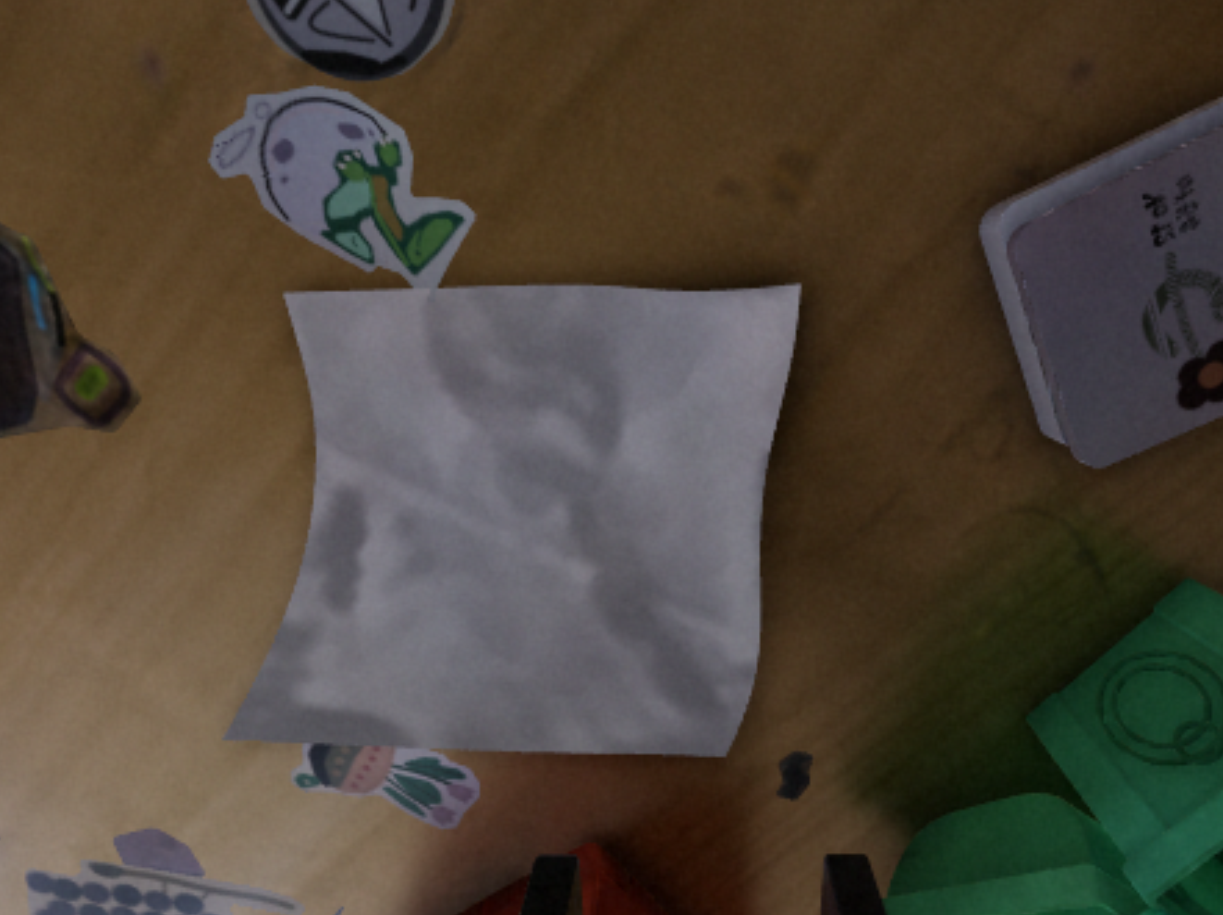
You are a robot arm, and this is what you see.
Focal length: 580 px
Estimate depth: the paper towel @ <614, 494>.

171 mm

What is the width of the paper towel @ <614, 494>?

134 mm

